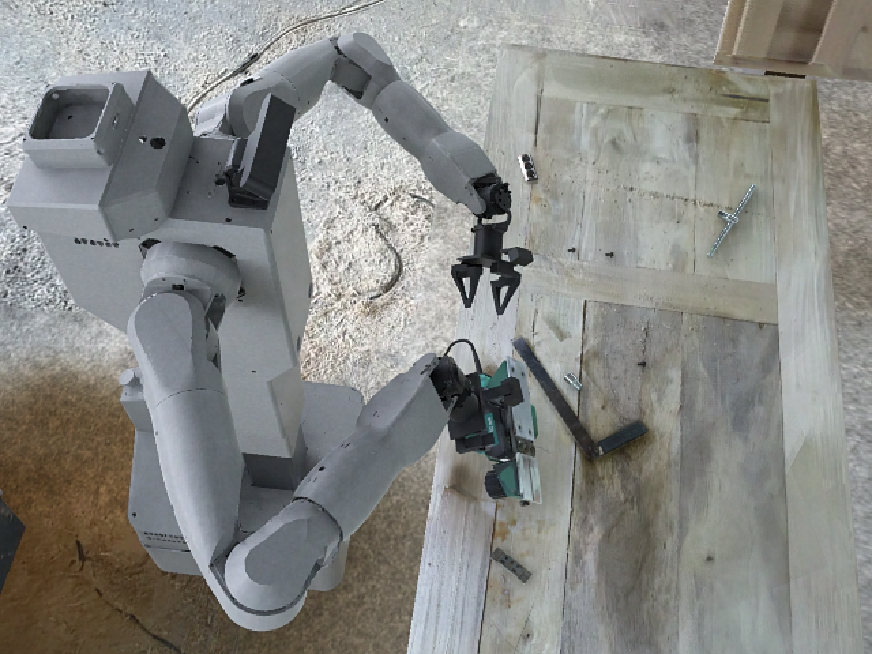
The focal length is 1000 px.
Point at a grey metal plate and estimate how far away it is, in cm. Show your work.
Position in the image: (502, 562)
Edge pixels: (493, 551), (528, 579)
Apparent size = √((528 − 493)² + (579 − 551)²) = 45 px
Physical size ≈ 8.1 cm
Distance from the camera = focal length × physical size / apparent size = 1000 × 8.1 / 45 = 180.0 cm
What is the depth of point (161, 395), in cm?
143.7
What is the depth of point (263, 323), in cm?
173.5
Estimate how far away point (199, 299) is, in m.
1.543
